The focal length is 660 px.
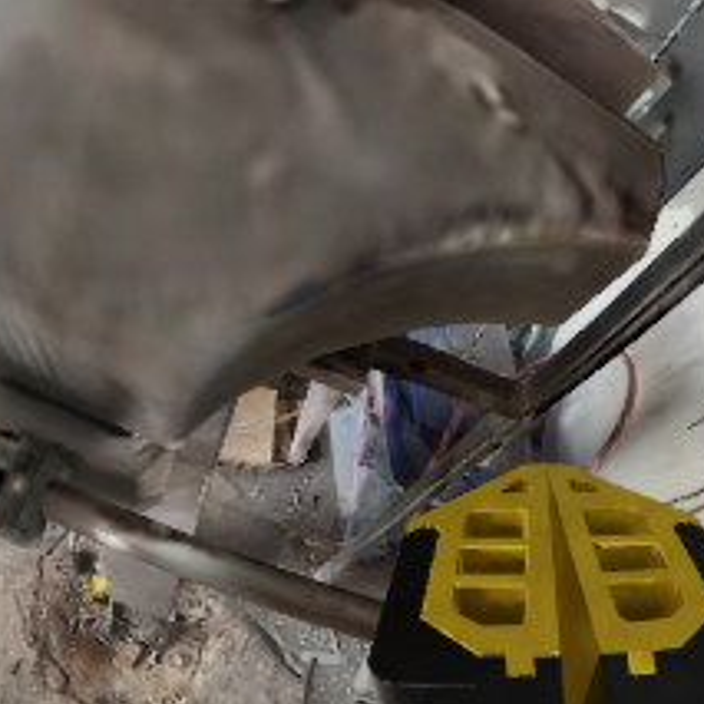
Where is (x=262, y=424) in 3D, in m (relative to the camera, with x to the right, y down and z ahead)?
(-0.137, 0.109, 0.998)

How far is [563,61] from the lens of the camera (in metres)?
0.119

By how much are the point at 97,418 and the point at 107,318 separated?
0.033 meters

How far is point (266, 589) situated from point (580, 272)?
0.297ft

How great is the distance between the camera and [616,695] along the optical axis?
0.070m

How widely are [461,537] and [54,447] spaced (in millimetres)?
97

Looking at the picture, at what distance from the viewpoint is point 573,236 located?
9.6 cm

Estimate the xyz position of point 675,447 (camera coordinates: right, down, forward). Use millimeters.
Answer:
(285, 86, 530)

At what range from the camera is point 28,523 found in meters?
0.132

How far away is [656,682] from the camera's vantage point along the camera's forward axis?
70 millimetres

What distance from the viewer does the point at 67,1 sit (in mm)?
77

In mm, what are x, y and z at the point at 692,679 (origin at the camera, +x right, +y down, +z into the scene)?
(42, 42, 69)

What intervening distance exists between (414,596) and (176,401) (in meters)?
0.052

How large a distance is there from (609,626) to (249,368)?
0.228 ft

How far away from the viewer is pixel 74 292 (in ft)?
0.320

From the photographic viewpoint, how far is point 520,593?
0.094 meters

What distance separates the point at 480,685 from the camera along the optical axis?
73mm

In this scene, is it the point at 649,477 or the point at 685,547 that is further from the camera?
the point at 649,477
